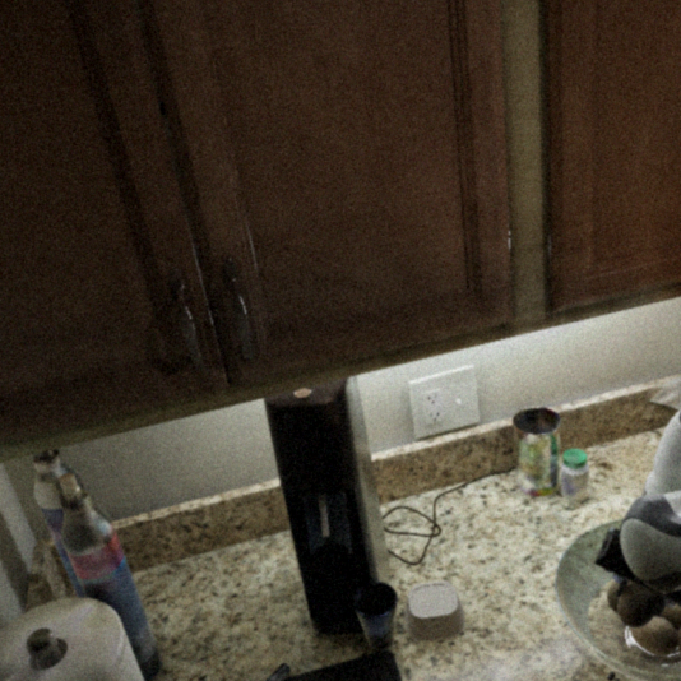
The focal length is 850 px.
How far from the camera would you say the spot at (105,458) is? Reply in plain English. Its depth is about 1.39 m.
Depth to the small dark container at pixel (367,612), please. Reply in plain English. That's 1.27 m.
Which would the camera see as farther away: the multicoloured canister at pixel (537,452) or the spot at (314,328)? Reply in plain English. The farther one is the multicoloured canister at pixel (537,452).
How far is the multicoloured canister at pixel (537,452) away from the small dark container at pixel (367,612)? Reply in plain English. approx 0.40 m
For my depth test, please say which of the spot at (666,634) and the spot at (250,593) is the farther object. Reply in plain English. Farther: the spot at (250,593)
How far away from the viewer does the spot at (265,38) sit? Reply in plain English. I'd say 0.83 m.
